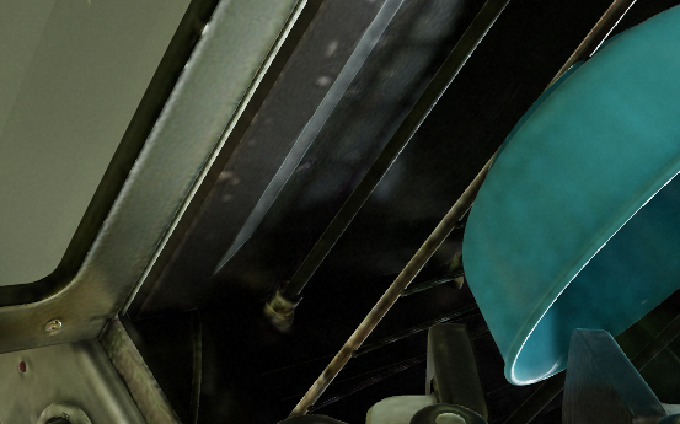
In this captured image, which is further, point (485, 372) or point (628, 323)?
point (485, 372)

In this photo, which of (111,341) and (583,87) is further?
(111,341)

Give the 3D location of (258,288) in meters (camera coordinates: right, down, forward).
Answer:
(-0.034, 0.032, 0.357)

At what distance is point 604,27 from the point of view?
191mm

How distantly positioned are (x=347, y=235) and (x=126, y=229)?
0.129 meters

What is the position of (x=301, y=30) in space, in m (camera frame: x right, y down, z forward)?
(-0.011, -0.054, 0.252)

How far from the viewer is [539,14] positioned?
342 mm

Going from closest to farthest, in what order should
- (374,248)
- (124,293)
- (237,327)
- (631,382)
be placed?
(631,382), (124,293), (237,327), (374,248)

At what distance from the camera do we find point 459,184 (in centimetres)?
41.9

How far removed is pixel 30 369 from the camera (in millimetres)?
328

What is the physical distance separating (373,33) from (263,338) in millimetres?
137

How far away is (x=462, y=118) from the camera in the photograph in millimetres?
369

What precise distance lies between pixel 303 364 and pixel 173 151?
0.396 feet

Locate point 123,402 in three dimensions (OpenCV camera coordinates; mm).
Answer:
(-77, 68, 300)

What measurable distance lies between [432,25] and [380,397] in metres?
0.157

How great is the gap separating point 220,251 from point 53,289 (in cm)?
6.3

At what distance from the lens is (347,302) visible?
0.397m

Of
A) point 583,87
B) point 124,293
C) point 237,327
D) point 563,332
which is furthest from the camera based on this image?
point 237,327

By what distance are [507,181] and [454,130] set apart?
0.191 m

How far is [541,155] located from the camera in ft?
0.583

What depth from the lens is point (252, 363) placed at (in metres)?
0.332

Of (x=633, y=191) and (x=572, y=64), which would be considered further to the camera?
(x=572, y=64)

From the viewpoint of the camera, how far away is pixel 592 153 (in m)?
0.169
